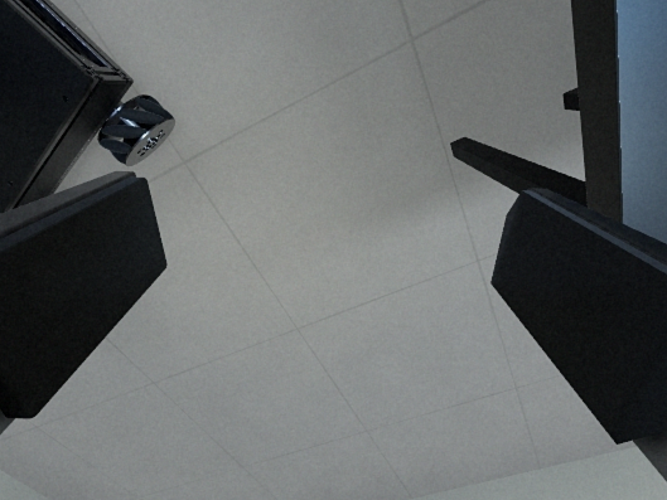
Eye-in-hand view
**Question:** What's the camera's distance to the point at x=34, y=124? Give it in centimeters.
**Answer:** 55.7

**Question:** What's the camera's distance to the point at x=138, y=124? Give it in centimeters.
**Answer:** 70.1

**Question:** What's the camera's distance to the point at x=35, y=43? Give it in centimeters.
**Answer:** 50.3

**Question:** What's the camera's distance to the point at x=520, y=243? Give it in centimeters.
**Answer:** 6.8

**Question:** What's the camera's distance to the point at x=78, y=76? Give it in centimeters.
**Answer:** 52.4

